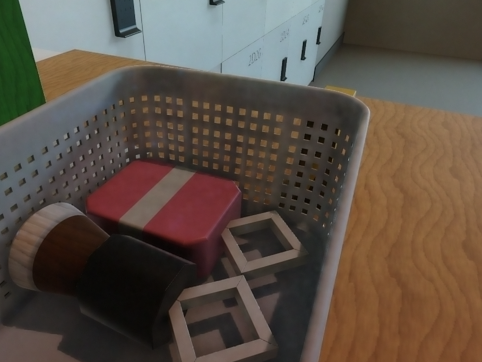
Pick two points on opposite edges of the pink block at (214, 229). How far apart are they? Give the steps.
True size ~ 7.8 cm
Edges: (111, 178), (291, 267)
Size in the image = sqrt((291 - 111)**2 + (267 - 178)**2) = 201 px
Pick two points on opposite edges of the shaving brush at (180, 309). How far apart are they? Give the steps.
True size ~ 8.1 cm
Edges: (27, 219), (265, 360)
Size in the image = sqrt((265 - 27)**2 + (360 - 219)**2) = 277 px
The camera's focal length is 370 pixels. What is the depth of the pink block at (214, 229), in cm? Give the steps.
Distance from the camera = focal length * true size / size in the image = 370 * 7.8 / 201 = 14.4 cm
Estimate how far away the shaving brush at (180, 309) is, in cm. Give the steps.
Distance from the camera = focal length * true size / size in the image = 370 * 8.1 / 277 = 10.8 cm
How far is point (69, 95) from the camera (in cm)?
12.5
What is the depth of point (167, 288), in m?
0.099
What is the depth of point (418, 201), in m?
0.179
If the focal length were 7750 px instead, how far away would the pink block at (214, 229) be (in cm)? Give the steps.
Distance from the camera = focal length * true size / size in the image = 7750 * 7.8 / 201 = 300.7 cm
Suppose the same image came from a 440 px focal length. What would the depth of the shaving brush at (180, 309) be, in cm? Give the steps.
Distance from the camera = focal length * true size / size in the image = 440 * 8.1 / 277 = 12.9 cm
